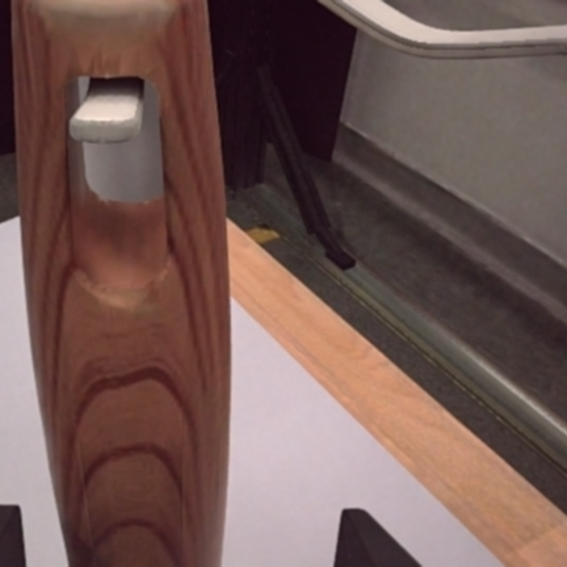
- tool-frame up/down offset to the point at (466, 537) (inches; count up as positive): -11.6
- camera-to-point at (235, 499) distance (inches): 20.6
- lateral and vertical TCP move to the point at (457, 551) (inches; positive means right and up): 6.4, -11.6
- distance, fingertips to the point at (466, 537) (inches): 17.7
